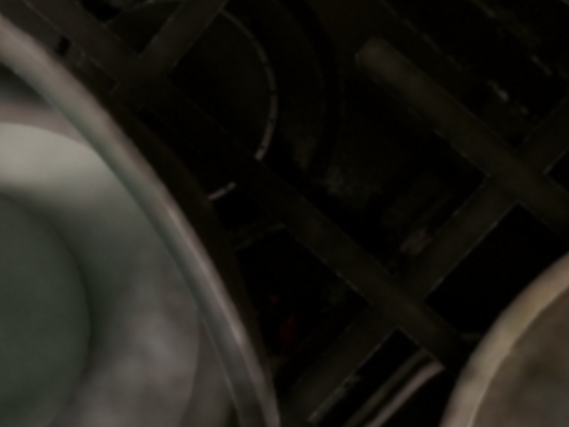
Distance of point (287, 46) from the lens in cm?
around 21.7 centimetres

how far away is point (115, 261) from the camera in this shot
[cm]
around 16.8 centimetres

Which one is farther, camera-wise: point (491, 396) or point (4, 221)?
point (491, 396)

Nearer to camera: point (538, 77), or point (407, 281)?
point (407, 281)

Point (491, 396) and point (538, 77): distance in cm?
around 11.2 centimetres

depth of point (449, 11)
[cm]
around 20.7 centimetres

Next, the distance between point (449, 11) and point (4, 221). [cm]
around 17.0 centimetres

